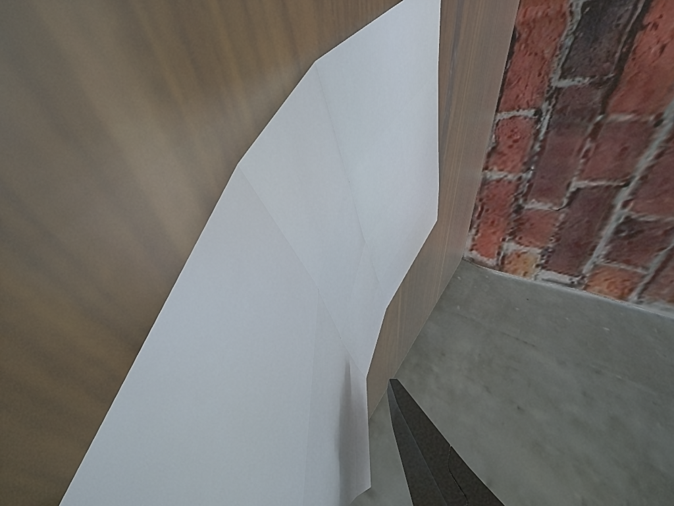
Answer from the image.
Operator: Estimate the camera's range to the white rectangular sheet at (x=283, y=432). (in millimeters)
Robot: Maybe 53 mm.
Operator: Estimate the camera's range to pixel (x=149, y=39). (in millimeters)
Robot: Maybe 62 mm.
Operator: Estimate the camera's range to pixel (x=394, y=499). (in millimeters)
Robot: Maybe 267 mm.
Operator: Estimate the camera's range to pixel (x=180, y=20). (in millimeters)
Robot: Maybe 66 mm.
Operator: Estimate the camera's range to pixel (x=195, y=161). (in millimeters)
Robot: Maybe 79 mm.
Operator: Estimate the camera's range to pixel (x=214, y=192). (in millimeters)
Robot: Maybe 86 mm.
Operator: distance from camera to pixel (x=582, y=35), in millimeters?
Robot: The depth is 325 mm.
